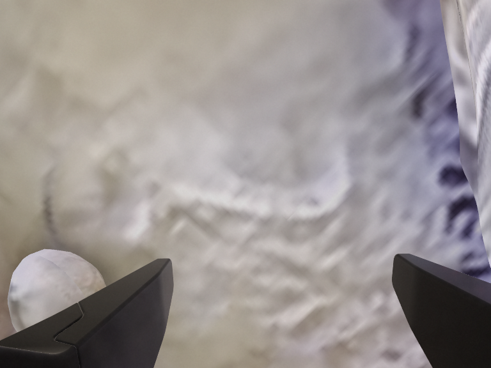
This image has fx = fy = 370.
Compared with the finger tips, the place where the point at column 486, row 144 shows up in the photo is higher.
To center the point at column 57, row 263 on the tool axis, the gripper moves 100 millimeters to the left and 26 millimeters down.
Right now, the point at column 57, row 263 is 118 millimeters from the gripper tips.
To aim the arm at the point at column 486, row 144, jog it 75 millimeters to the right and 35 millimeters up.
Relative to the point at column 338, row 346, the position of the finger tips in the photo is higher.
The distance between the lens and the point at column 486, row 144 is 131 millimeters.
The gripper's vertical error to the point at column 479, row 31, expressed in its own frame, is 74 millimeters up.
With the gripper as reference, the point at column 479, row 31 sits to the right.
